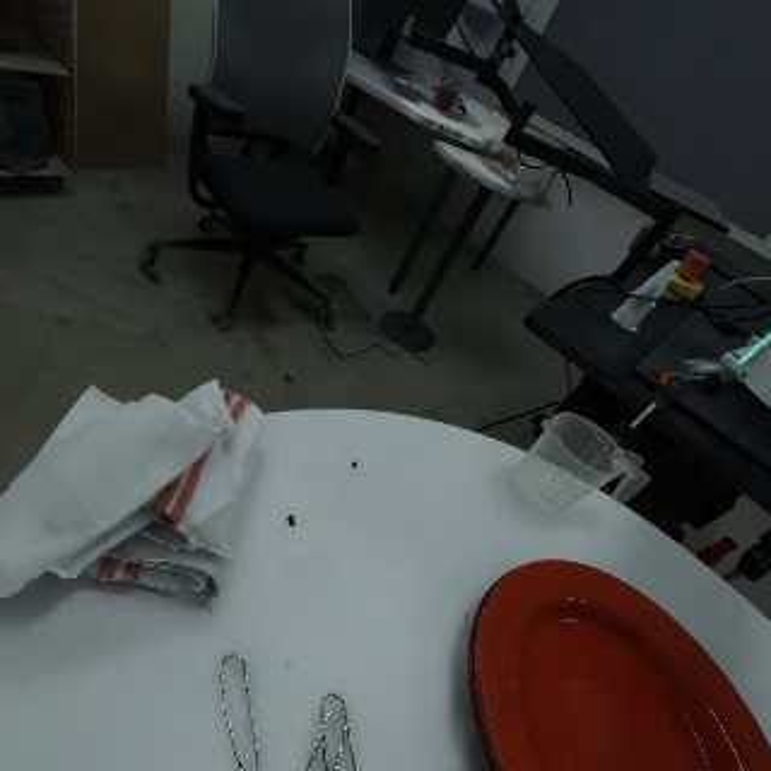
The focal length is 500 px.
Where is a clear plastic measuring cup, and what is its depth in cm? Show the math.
Position in the image: (574, 451)
Edge pixels: (552, 512), (607, 436)
Span in the image = sqrt((607 - 552)^2 + (512 - 436)^2) = 94 px
True span ≈ 10.3 cm
Depth = focal length * true span / span in the image = 500 * 10.3 / 94 = 54.8 cm
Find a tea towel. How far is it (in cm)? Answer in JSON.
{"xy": [124, 483], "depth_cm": 30.8}
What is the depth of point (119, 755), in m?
0.287
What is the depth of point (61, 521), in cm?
30.0
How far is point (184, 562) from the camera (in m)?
0.338
